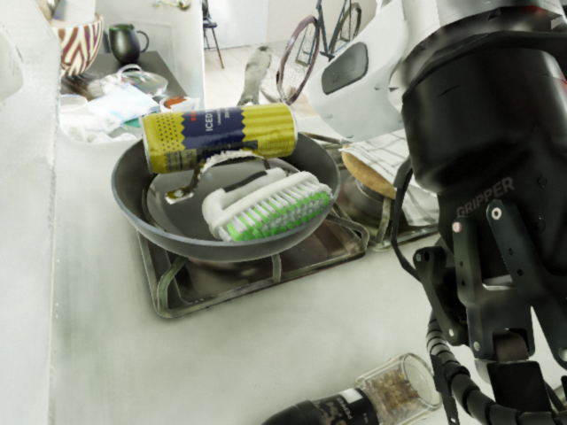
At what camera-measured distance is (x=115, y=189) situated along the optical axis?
0.277 m

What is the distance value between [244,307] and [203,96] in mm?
1479

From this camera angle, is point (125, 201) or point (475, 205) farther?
point (125, 201)

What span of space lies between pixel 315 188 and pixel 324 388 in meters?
0.150

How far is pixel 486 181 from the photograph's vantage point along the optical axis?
0.159m

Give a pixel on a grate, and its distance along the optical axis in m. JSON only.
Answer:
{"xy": [161, 295], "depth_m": 0.269}

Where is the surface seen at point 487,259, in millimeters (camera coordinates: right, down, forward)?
(94, 22, 157)

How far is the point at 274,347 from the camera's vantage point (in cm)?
26.8

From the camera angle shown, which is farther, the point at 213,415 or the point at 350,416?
the point at 213,415

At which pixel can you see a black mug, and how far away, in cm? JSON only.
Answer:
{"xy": [120, 35], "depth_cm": 113.5}

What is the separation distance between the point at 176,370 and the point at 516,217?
23.3cm

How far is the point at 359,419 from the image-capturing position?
0.202 m

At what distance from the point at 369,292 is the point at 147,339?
19.4cm

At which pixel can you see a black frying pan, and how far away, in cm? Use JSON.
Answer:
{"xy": [131, 165], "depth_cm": 32.6}

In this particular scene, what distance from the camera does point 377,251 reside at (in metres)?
0.362

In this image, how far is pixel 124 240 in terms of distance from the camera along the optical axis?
34.6cm

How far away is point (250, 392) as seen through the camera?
0.791 feet

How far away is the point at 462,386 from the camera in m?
0.149

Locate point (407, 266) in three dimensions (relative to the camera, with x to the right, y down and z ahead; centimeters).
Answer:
(10.4, 4.5, 28.6)

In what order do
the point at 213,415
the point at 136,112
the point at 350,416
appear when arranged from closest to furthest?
the point at 350,416 → the point at 213,415 → the point at 136,112
